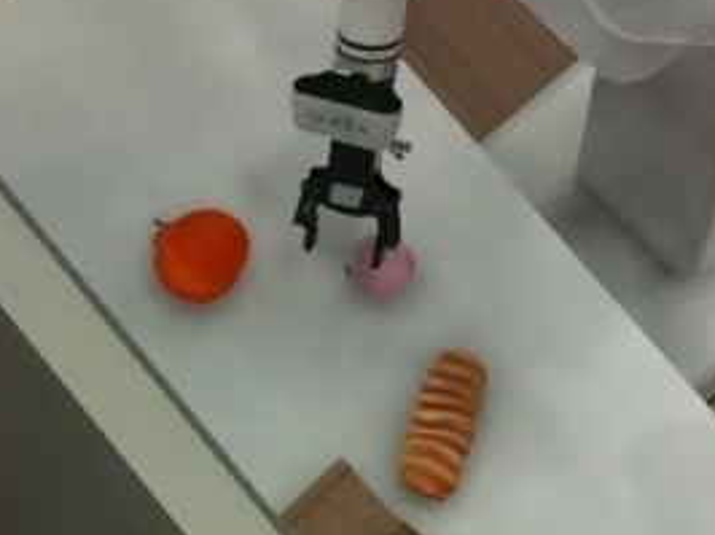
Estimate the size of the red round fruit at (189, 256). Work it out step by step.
Physical size ~ 9.2 cm
Opposite edges: (153, 256), (247, 256)
Size in pixels = 247 - 153 = 94 px
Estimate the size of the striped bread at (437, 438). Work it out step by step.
Physical size ~ 14.7 cm
Opposite edges: (421, 496), (463, 352)
Size in pixels = sqrt((463 - 421)**2 + (496 - 352)**2) = 150 px
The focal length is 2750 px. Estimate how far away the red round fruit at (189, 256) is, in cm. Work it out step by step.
Depth = focal length * physical size / size in pixels = 2750 * 9.2 / 94 = 269.1 cm
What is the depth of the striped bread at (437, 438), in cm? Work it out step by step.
Depth = focal length * physical size / size in pixels = 2750 * 14.7 / 150 = 269.5 cm
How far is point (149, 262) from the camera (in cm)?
270.8
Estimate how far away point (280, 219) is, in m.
2.71
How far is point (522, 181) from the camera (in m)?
3.16
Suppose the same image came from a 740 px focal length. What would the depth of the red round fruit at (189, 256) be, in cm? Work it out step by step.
Depth = focal length * physical size / size in pixels = 740 * 9.2 / 94 = 72.4 cm
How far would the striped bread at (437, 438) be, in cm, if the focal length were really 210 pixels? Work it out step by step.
Depth = focal length * physical size / size in pixels = 210 * 14.7 / 150 = 20.6 cm
